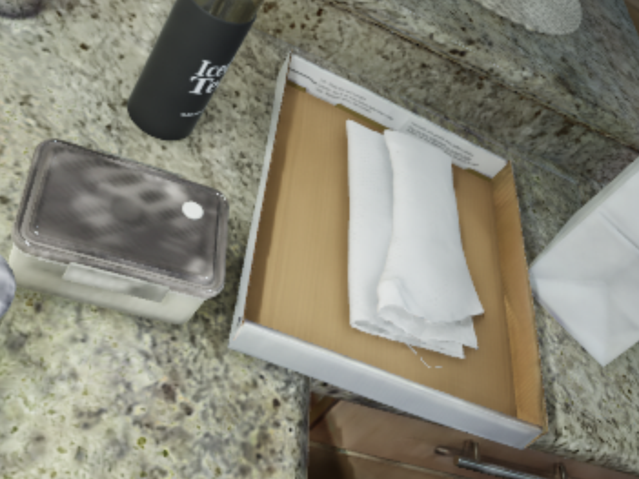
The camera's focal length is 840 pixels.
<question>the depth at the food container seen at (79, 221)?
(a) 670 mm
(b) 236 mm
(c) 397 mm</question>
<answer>(a) 670 mm</answer>
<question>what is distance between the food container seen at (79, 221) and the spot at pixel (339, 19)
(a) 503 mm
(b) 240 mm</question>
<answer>(a) 503 mm</answer>
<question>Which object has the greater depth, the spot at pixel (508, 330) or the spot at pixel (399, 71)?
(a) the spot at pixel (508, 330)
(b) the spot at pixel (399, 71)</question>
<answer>(b) the spot at pixel (399, 71)</answer>
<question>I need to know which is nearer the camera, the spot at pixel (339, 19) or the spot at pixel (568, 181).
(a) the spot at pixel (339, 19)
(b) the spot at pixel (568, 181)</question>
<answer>(a) the spot at pixel (339, 19)</answer>
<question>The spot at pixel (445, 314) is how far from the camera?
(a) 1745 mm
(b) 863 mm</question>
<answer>(b) 863 mm</answer>
